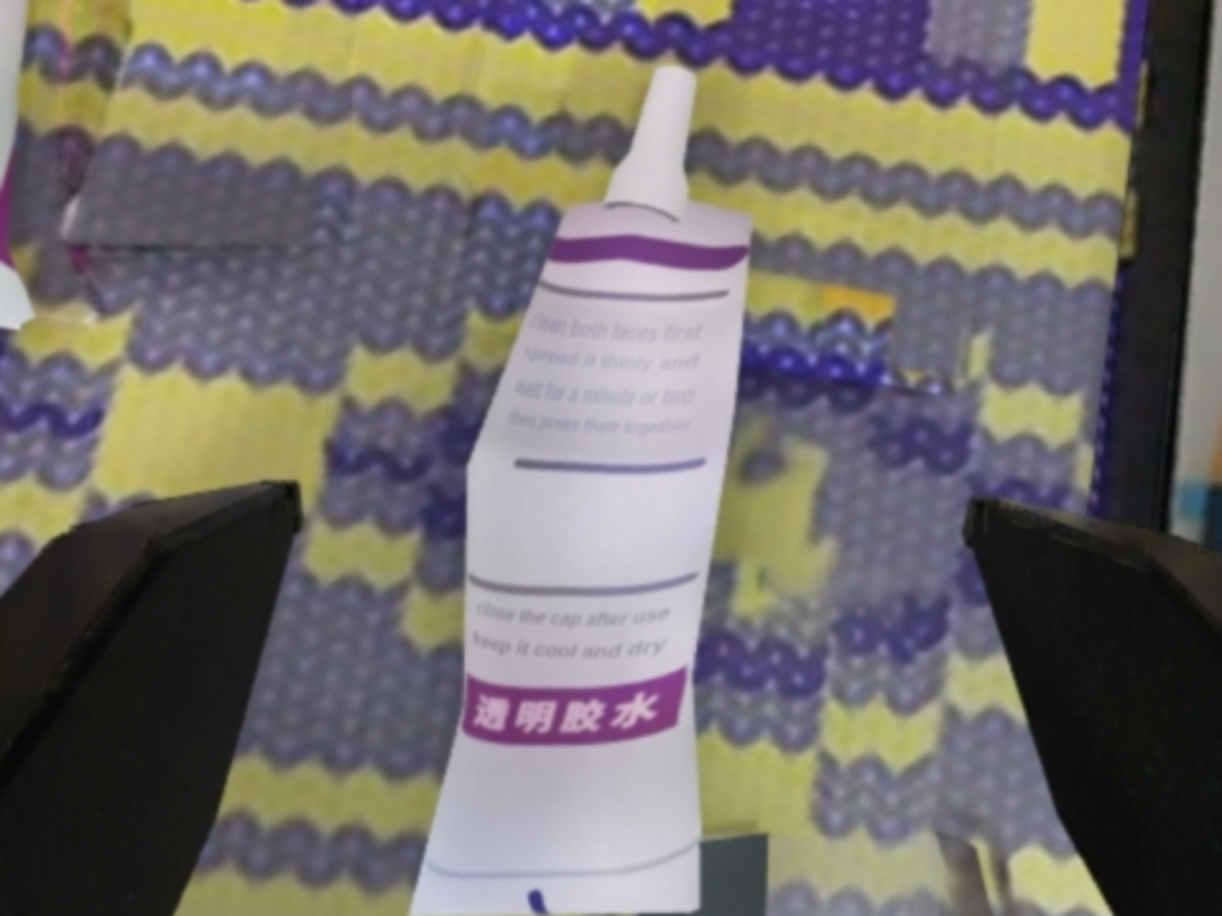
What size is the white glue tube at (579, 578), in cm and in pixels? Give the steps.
True span ≈ 11.8 cm
Opposite edges: (553, 913), (609, 209)
Span in the image = √((609 − 553)² + (913 − 209)²) = 706 px
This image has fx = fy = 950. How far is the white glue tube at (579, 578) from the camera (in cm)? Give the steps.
Depth = focal length × true span ÷ span in the image = 950 × 11.8 ÷ 706 = 15.9 cm
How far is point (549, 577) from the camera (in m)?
0.159
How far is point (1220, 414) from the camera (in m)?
0.178
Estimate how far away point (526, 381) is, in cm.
16.3
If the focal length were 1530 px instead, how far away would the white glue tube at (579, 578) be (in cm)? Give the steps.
Depth = focal length × true span ÷ span in the image = 1530 × 11.8 ÷ 706 = 25.6 cm
